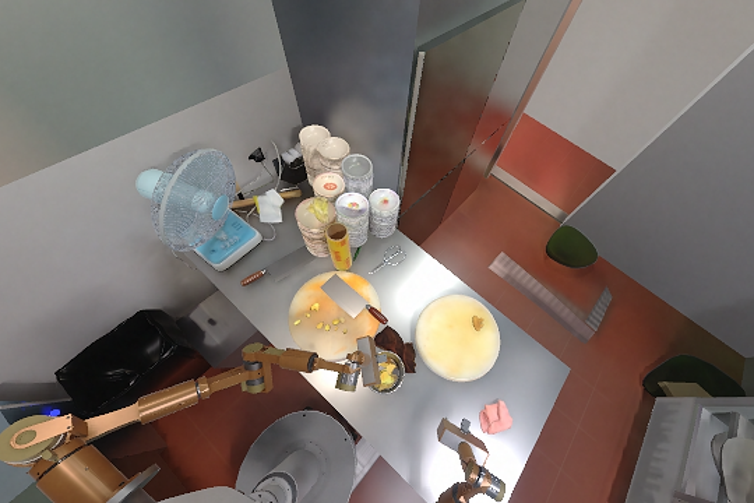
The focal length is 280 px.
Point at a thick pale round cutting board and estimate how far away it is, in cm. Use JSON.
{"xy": [436, 340], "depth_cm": 121.3}
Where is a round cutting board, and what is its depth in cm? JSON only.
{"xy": [327, 344], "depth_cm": 113.0}
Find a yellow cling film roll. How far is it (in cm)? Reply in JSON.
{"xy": [337, 248], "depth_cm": 113.1}
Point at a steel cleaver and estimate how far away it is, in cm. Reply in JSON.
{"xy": [345, 294], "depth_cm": 122.6}
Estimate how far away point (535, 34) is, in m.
1.356
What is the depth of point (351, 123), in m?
1.203
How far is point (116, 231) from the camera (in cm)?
110.8
